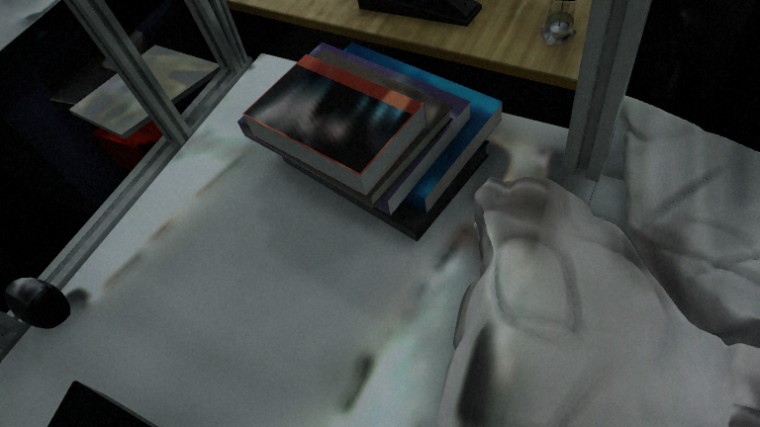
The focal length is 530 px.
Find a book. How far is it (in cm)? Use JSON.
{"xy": [303, 113], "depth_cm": 64.9}
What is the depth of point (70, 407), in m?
0.564
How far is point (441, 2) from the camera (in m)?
0.869
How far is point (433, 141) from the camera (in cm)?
68.1
